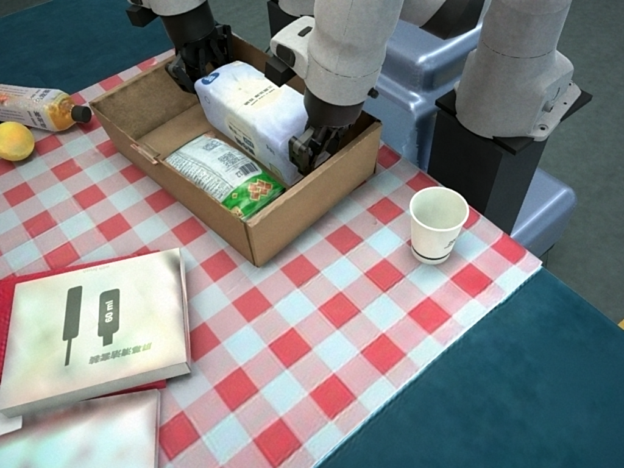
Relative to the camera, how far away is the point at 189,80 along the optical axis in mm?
838

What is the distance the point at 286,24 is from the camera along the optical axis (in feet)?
3.811

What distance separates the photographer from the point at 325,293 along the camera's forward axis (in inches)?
27.83

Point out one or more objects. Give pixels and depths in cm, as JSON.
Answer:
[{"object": "white product box", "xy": [117, 311], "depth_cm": 65.7}, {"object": "white paper cup", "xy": [439, 203], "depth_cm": 71.4}, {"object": "orange drink bottle", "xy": [36, 105], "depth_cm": 89.3}, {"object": "yellow ball", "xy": [22, 141], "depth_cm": 86.0}]

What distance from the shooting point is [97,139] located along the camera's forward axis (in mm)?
918

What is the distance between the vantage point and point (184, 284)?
0.701 metres

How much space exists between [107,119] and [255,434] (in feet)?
1.618

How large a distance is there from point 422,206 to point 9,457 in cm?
56.6

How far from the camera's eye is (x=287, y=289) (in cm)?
71.3

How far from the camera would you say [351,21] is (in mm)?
520

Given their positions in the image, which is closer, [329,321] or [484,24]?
[329,321]

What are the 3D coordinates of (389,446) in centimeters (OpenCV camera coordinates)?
(8.4, 23.1, 58.4)

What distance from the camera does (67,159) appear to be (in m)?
0.890

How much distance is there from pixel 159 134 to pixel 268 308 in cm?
39.8

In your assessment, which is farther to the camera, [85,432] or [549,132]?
[549,132]

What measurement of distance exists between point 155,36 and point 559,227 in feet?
3.547

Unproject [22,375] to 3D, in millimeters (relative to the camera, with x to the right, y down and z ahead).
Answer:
(-328, 161, 610)

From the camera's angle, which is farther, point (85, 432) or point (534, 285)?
point (534, 285)
